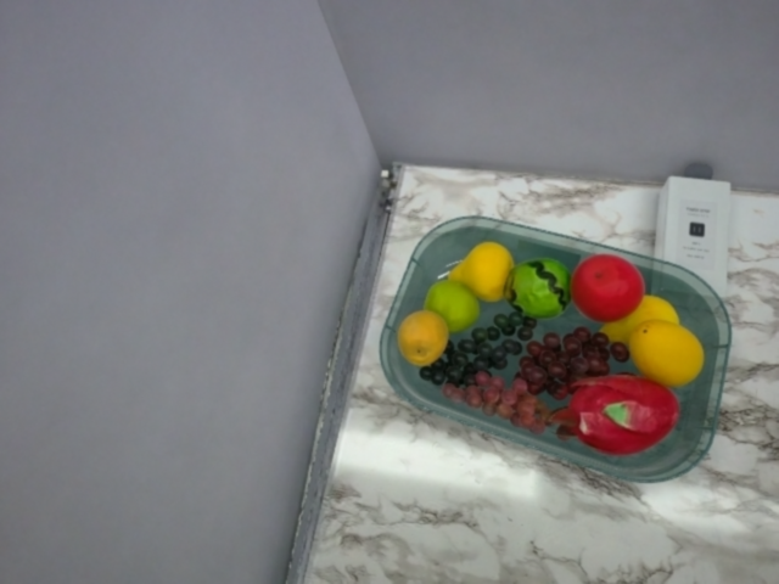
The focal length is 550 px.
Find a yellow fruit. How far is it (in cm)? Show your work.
Position in the image: (659, 347)
Opposite edges: (630, 337), (702, 368)
Size in the image = √((702 - 630)² + (368 - 337)²) = 78 px
Real size ≈ 8.1 cm
Distance from the camera = focal length × real size / size in the image = 550 × 8.1 / 78 = 57.1 cm
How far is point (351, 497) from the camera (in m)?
0.678
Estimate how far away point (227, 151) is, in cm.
46.8
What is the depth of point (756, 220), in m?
0.722
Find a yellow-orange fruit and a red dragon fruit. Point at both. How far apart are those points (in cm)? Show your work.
Yellow-orange fruit: at (422, 348), depth ≈ 64.1 cm
Red dragon fruit: at (614, 420), depth ≈ 57.0 cm
Difference across the image ≈ 20.4 cm
Depth difference = 64.1 - 57.0 = 7.1 cm
Straight-line distance = √(difference across the image² + depth difference²) = √(20.4² + 7.1²) = 21.6 cm
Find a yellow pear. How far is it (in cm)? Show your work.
Position in the image: (491, 256)
Opposite edges: (472, 291), (500, 245)
Size in the image = √((500 - 472)² + (291 - 245)²) = 54 px
Real size ≈ 6.7 cm
Distance from the camera = focal length × real size / size in the image = 550 × 6.7 / 54 = 68.2 cm
